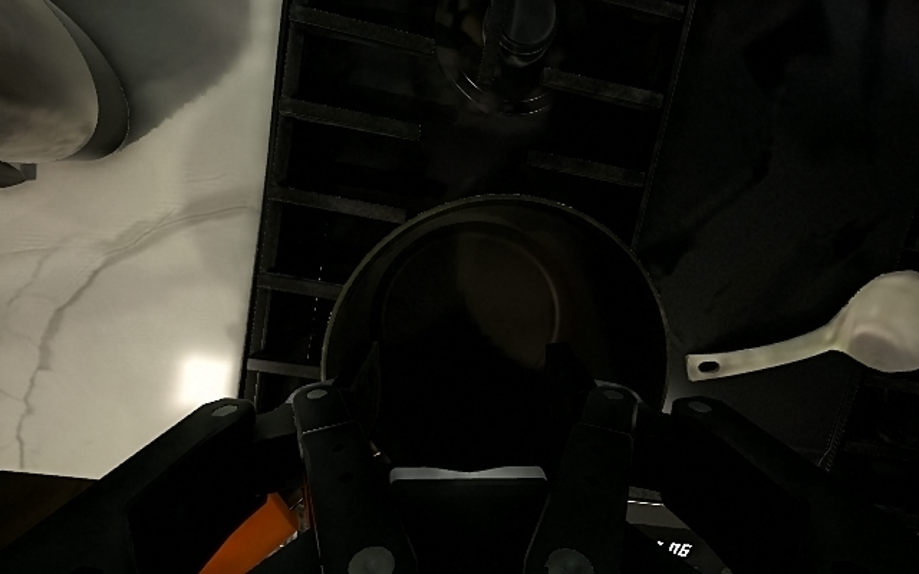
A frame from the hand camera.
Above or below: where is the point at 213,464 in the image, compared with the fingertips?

below

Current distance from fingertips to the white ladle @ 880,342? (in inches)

15.7

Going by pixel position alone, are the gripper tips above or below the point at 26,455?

above

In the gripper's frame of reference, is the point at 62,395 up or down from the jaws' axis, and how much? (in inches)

down 3.7

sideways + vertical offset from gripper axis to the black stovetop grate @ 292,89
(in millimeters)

left 114, then up 122

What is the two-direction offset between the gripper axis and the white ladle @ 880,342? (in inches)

right 13.6, then down 2.7

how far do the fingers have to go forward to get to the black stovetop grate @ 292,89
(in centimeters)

17.0

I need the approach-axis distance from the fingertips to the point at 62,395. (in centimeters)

14.7

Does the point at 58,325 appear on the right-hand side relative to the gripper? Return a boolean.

false

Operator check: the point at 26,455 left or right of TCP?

left

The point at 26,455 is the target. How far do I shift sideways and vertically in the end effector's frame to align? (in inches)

left 13.0, then down 5.5

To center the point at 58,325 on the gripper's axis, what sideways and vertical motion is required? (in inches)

left 11.7, then down 1.6

